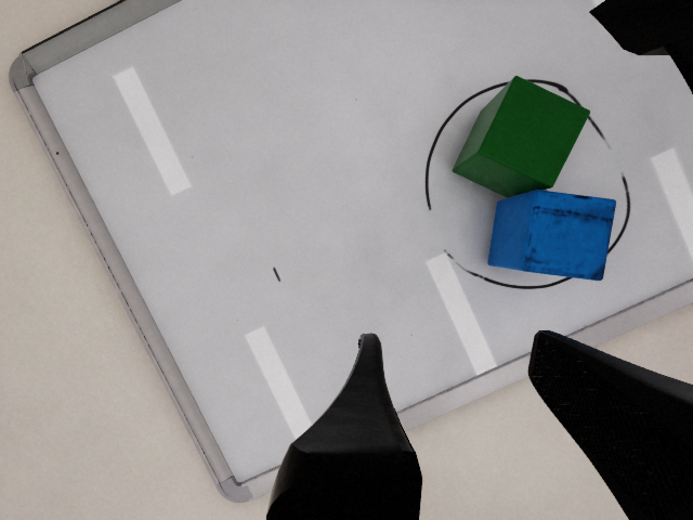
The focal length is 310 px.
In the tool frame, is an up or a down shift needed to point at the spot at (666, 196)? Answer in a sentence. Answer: Shift up.
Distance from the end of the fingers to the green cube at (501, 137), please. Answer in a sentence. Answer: I estimate 5.0 in.
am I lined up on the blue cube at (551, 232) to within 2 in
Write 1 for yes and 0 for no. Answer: 0
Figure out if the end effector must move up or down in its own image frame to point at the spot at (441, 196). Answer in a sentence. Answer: That's a move up.
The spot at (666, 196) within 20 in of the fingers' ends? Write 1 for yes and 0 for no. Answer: 1
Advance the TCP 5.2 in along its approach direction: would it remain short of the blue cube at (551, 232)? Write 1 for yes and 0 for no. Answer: 0
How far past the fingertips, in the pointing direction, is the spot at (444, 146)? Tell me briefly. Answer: 5.2 in more.
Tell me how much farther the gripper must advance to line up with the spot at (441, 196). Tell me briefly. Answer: 4.9 in or so.
